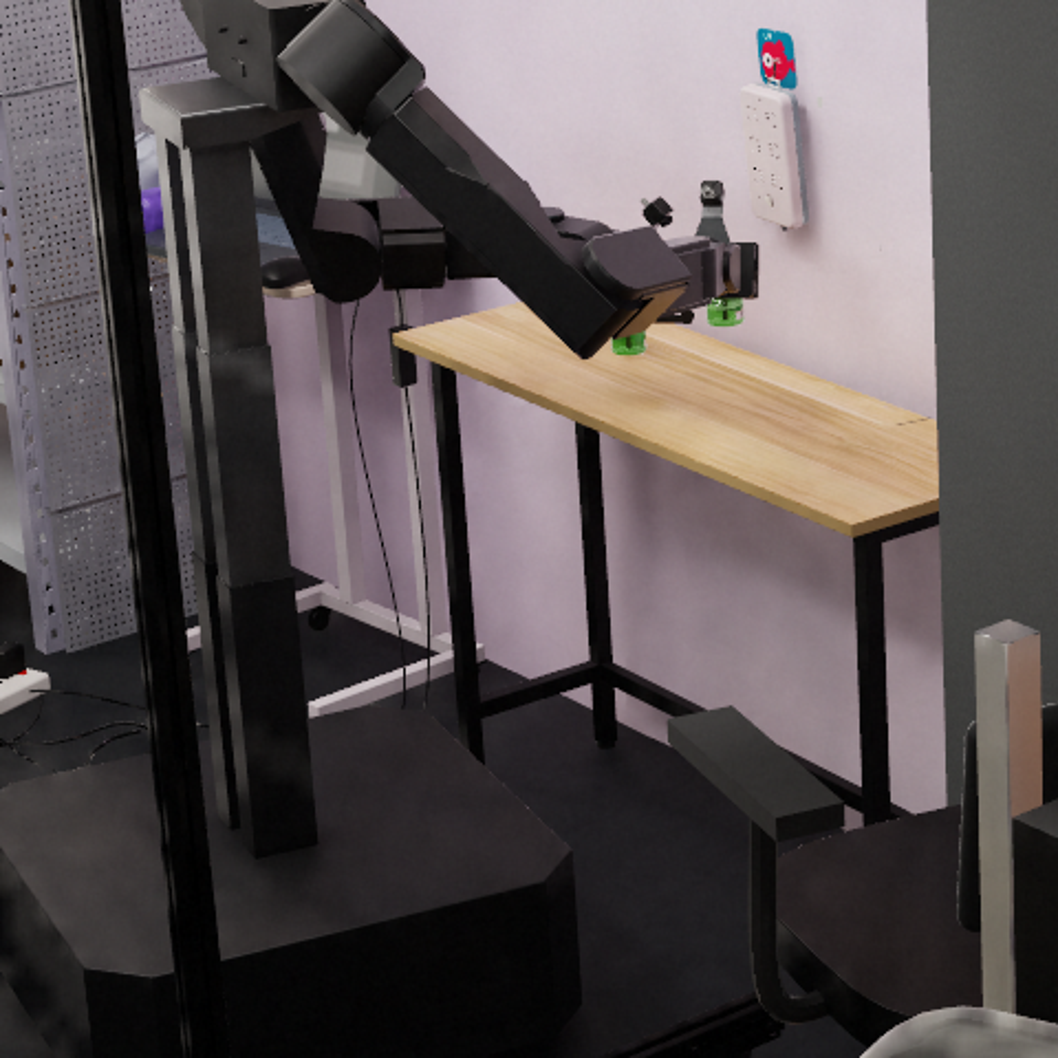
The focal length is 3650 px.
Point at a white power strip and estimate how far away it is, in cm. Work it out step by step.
Position in the image: (768, 157)
Edge pixels: (767, 83), (782, 231)
Apparent size = sqrt((782 - 767)**2 + (231 - 83)**2) = 149 px
Physical size ~ 19.3 cm
Depth = focal length * physical size / apparent size = 3650 * 19.3 / 149 = 472.8 cm
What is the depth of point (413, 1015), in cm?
427.9
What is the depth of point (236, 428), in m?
4.212
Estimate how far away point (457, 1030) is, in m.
4.312
